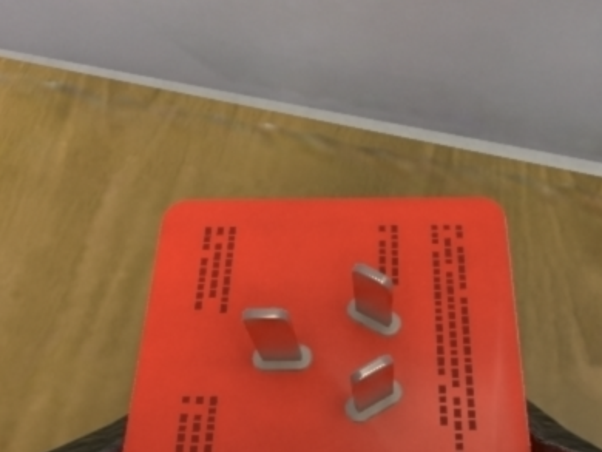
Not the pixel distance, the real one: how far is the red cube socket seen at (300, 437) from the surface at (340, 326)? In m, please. Roughly 0.019 m
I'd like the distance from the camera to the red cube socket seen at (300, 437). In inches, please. Roughly 3.8 in
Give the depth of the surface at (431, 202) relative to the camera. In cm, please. Roughly 11.4 cm
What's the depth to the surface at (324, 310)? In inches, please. Roughly 4.2 in
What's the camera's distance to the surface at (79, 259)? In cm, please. Roughly 19.0 cm
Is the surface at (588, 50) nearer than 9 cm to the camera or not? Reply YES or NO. NO
